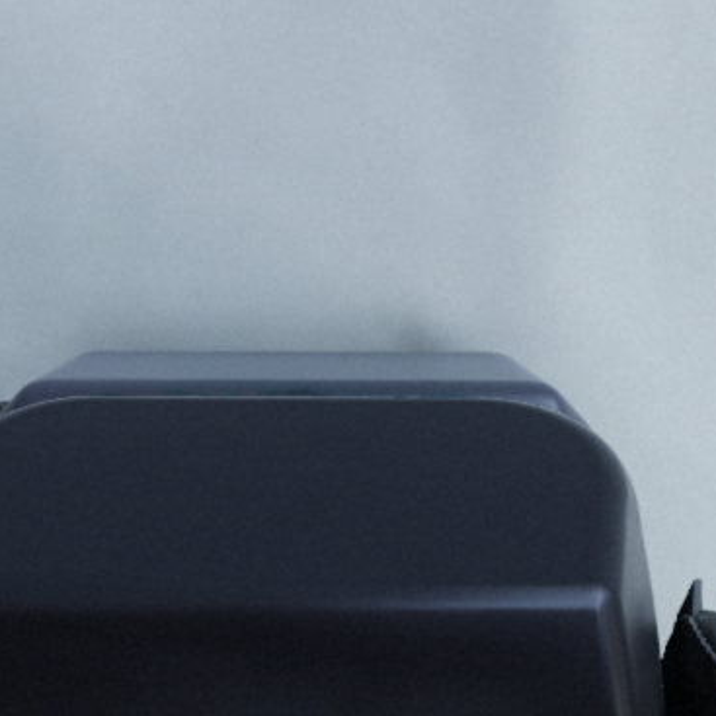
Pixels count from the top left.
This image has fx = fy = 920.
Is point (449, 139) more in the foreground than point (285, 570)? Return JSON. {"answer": false}
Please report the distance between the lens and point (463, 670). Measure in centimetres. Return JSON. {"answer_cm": 8.5}
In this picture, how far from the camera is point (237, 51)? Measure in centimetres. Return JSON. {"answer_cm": 15.5}
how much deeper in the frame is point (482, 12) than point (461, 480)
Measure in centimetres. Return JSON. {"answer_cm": 5.4}
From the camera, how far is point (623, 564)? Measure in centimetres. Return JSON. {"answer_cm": 9.4}
